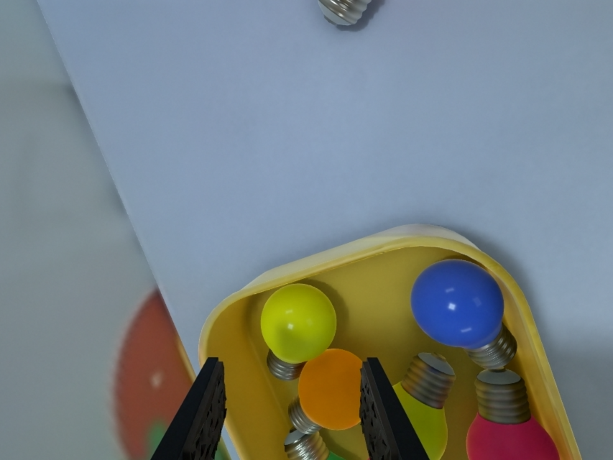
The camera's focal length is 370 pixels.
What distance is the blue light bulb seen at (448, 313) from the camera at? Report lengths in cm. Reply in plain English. It's about 17.1 cm away.
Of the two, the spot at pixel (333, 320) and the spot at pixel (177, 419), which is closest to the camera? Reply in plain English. the spot at pixel (177, 419)
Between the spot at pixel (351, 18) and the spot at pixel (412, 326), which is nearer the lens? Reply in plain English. That would be the spot at pixel (351, 18).
